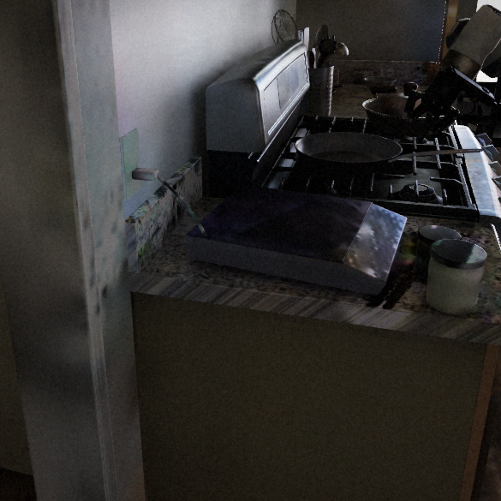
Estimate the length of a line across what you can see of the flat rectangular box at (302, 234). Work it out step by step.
Real size ≈ 35.8 cm
Edge pixels: (207, 215), (396, 253)
Size in the image = √((396 − 207)² + (253 − 215)²) = 193 px
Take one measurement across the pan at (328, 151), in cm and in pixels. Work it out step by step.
Real size ≈ 39.6 cm
Edge pixels: (297, 153), (472, 153)
Size in the image = 472 − 297 = 175 px
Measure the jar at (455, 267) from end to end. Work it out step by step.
Real size ≈ 12.0 cm
Edge pixels: (449, 314), (460, 239)
Size in the image = √((460 − 449)² + (314 − 239)²) = 76 px
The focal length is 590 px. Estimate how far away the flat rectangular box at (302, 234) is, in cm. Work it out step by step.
Distance from the camera = focal length × real size ÷ size in the image = 590 × 35.8 ÷ 193 = 109.4 cm
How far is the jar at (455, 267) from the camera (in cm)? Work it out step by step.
Distance from the camera = focal length × real size ÷ size in the image = 590 × 12.0 ÷ 76 = 93.2 cm
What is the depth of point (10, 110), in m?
0.796
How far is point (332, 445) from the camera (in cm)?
111.2
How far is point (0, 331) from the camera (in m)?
1.623
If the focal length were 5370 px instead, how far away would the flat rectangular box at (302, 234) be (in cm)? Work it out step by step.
Distance from the camera = focal length × real size ÷ size in the image = 5370 × 35.8 ÷ 193 = 996.1 cm
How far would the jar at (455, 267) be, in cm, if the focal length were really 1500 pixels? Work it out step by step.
Distance from the camera = focal length × real size ÷ size in the image = 1500 × 12.0 ÷ 76 = 236.8 cm
